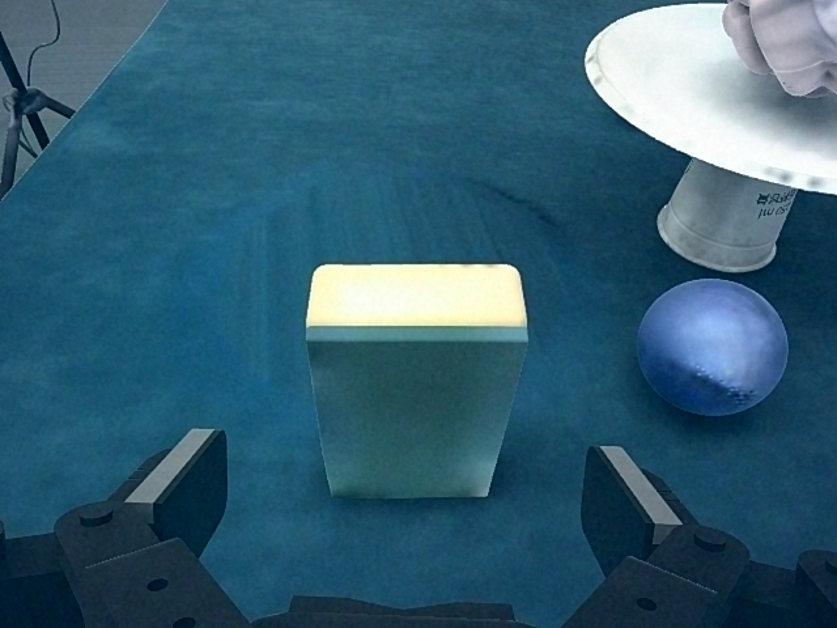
> Edge to edge, how wide is the sponge?
a: 4 centimetres b: 7 centimetres
b
> Of the purple blue ball and the sponge, which one is farther from the camera?
a: the purple blue ball b: the sponge
a
